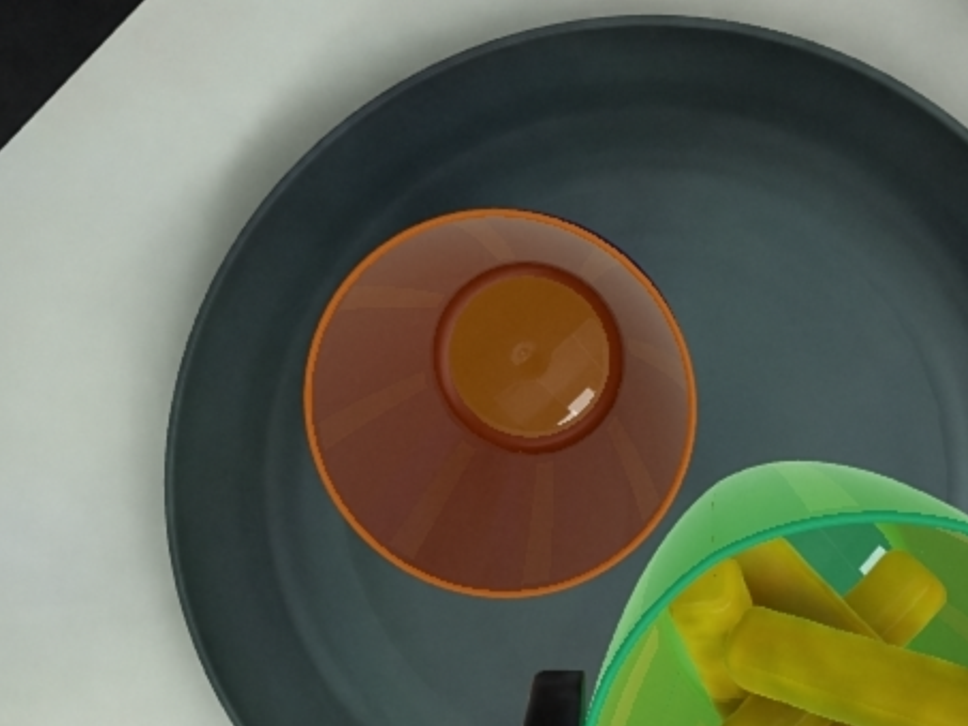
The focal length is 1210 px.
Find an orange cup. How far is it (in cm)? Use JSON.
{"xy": [575, 408], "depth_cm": 31.7}
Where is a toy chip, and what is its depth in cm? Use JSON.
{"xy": [949, 722], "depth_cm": 16.4}
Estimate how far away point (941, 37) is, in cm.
31.9
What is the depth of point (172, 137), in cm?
33.0
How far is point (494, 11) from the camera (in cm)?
32.1
